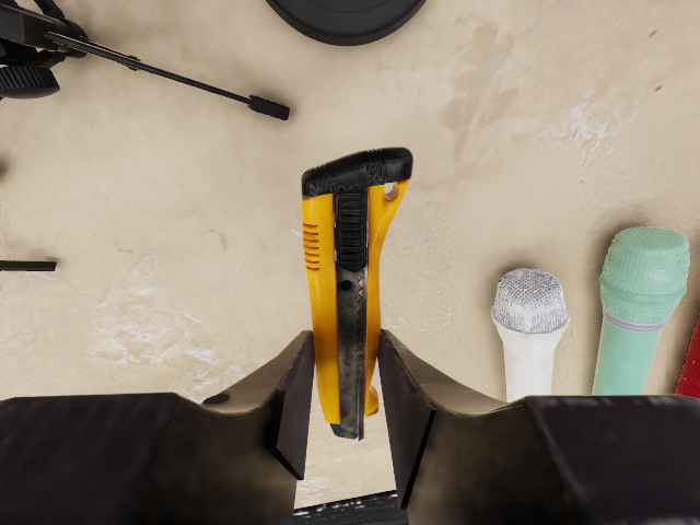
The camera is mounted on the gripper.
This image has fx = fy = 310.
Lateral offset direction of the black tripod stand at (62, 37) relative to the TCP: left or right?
Looks like left.

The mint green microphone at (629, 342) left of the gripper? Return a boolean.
false

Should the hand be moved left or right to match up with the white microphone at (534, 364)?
I'd say right.

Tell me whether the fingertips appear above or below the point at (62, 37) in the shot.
The fingertips appear below the point at (62, 37) in the shot.

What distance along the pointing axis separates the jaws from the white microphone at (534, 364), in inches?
Still 1.3 inches.

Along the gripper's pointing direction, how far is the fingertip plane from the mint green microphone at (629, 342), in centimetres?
4.2 centimetres or so.

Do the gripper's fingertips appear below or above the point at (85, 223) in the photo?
The gripper's fingertips appear below the point at (85, 223) in the photo.

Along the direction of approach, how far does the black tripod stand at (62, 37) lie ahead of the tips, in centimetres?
Looks like 7.7 centimetres.

